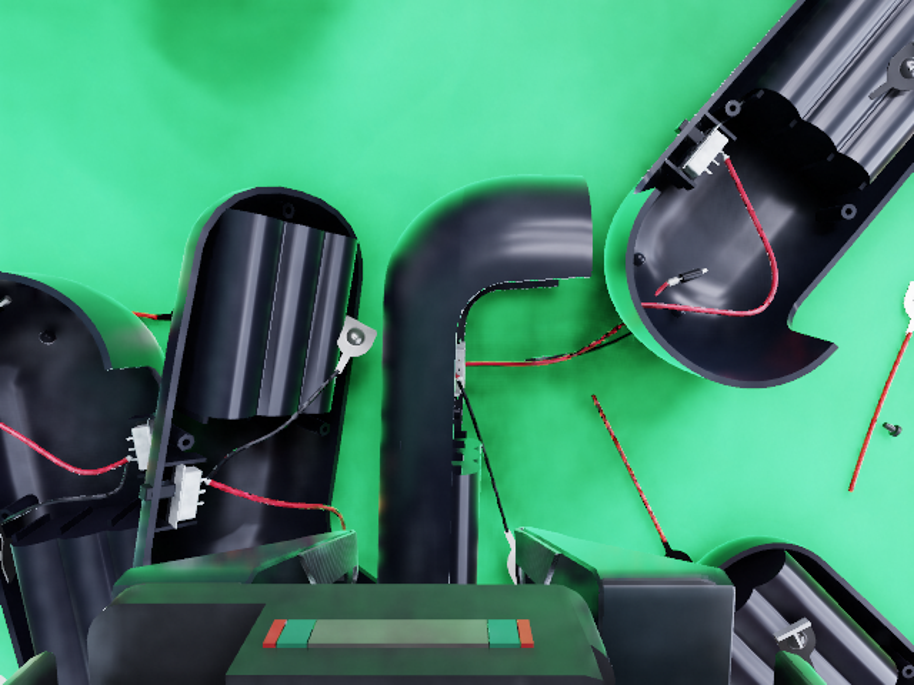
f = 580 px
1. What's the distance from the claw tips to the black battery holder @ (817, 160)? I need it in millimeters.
It measures 157mm.
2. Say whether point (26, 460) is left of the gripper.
Yep.
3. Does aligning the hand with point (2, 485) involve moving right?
Nope.
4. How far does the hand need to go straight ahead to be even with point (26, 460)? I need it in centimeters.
Point (26, 460) is 2.2cm ahead.
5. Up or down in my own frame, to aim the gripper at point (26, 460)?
In gripper coordinates, pointing straight at point (26, 460) requires the gripper to move up.
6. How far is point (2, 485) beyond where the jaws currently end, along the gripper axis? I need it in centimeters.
Roughly 1.5cm ahead of the tips.
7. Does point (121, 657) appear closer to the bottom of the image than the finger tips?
Yep.
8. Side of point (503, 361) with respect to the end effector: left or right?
Looks like right.
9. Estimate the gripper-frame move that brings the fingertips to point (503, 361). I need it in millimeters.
Move the gripper 20mm right, 51mm up and 26mm forward.
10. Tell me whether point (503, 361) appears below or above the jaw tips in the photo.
In the photo, point (503, 361) is above the jaw tips.
